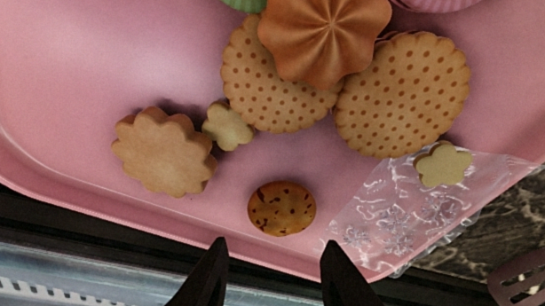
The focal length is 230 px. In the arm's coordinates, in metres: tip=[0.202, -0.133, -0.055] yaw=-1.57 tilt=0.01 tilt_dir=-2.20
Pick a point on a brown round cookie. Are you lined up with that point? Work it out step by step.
Brown round cookie: at (266, 206)
Going straight down, the gripper lands at: (273, 217)
Gap right in the picture ≈ -0.003 m
Gap up in the picture ≈ 0.008 m
Picture right, in the arm's axes = (cos(yaw), sin(yaw)) = (cos(-1.57), sin(-1.57)) = (0.001, -1.000)
Picture up, in the arm's axes = (-sin(yaw), cos(yaw)) = (1.000, 0.001)
Move = gap right × picture right + gap up × picture up = -0.003 × (0.001, -1.000) + 0.008 × (1.000, 0.001) = (0.008, 0.003) m
New position = tip + move = (0.202, -0.133) + (0.008, 0.003) = (0.210, -0.130) m
Length of the move = √(0.008² + 0.003²) = 0.009 m
Lined up (within 0.02 m)? 0.009 < 0.02, so yes
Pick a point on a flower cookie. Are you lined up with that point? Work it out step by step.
Flower cookie: at (144, 153)
Going straight down, the gripper lands at: (273, 217)
Gap right in the picture ≈ -0.053 m
Gap up in the picture ≈ 0.037 m
Picture right, in the arm's axes = (cos(yaw), sin(yaw)) = (cos(-1.57), sin(-1.57)) = (0.001, -1.000)
Picture up, in the arm's axes = (-sin(yaw), cos(yaw)) = (1.000, 0.001)
Move = gap right × picture right + gap up × picture up = -0.053 × (0.001, -1.000) + 0.037 × (1.000, 0.001) = (0.037, 0.053) m
New position = tip + move = (0.202, -0.133) + (0.037, 0.053) = (0.239, -0.080) m
Length of the move = √(0.037² + 0.053²) = 0.065 m
Lined up (within 0.02 m)? 0.065 ≥ 0.02, so no
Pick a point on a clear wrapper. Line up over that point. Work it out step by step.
Clear wrapper: at (451, 190)
Going straight down, the gripper lands at: (273, 217)
Gap right in the picture ≈ 0.080 m
Gap up in the picture ≈ 0.021 m
Picture right, in the arm's axes = (cos(yaw), sin(yaw)) = (cos(-1.57), sin(-1.57)) = (0.001, -1.000)
Picture up, in the arm's axes = (-sin(yaw), cos(yaw)) = (1.000, 0.001)
Move = gap right × picture right + gap up × picture up = 0.080 × (0.001, -1.000) + 0.021 × (1.000, 0.001) = (0.021, -0.080) m
New position = tip + move = (0.202, -0.133) + (0.021, -0.080) = (0.223, -0.213) m
Length of the move = √(0.021² + (-0.080)²) = 0.083 m
Lined up before the move (within 0.02 m)? 0.083 ≥ 0.02, so no
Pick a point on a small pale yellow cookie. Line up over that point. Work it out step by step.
Small pale yellow cookie: at (234, 128)
Going straight down, the gripper lands at: (273, 217)
Gap right in the picture ≈ -0.017 m
Gap up in the picture ≈ 0.047 m
Picture right, in the arm's axes = (cos(yaw), sin(yaw)) = (cos(-1.57), sin(-1.57)) = (0.001, -1.000)
Picture up, in the arm's axes = (-sin(yaw), cos(yaw)) = (1.000, 0.001)
Move = gap right × picture right + gap up × picture up = -0.017 × (0.001, -1.000) + 0.047 × (1.000, 0.001) = (0.047, 0.017) m
New position = tip + move = (0.202, -0.133) + (0.047, 0.017) = (0.249, -0.116) m
Length of the move = √(0.047² + 0.017²) = 0.050 m
Lined up before the move (within 0.02 m)? 0.050 ≥ 0.02, so no
